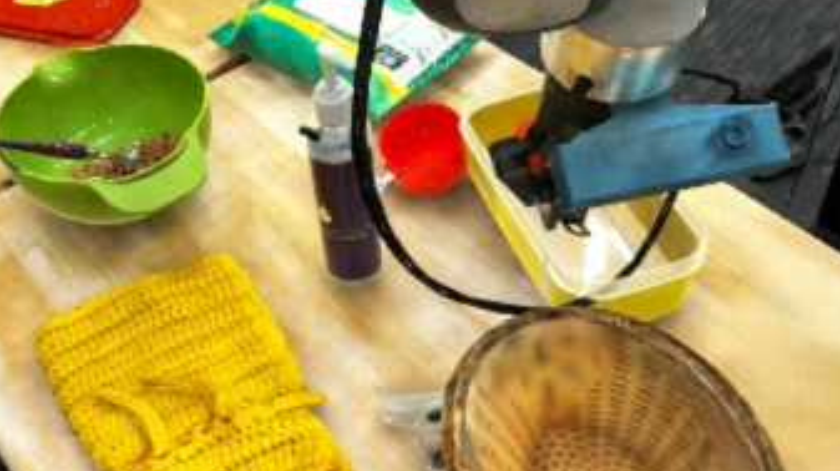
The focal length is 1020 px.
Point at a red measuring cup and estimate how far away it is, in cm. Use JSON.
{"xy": [415, 138], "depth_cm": 90.6}
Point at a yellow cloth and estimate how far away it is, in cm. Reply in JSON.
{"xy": [143, 360], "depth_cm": 77.3}
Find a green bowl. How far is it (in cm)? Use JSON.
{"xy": [123, 98], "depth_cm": 95.7}
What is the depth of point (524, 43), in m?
2.597
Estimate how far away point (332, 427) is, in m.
0.732
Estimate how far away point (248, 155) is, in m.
0.942
